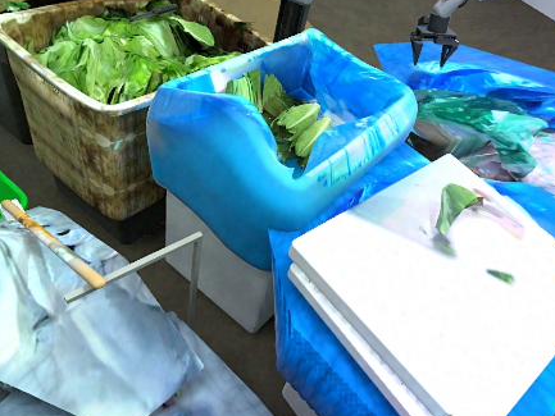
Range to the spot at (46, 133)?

approx. 141.2 centimetres

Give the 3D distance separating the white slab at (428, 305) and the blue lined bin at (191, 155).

approx. 61.8 centimetres

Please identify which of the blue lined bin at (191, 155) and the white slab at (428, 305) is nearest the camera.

the white slab

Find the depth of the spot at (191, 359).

approx. 105.7 centimetres

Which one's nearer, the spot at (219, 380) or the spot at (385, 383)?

the spot at (385, 383)

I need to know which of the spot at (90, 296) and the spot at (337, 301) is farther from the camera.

the spot at (90, 296)

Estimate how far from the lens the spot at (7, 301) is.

approx. 108.2 centimetres

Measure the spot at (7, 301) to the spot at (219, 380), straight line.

approx. 49.7 centimetres

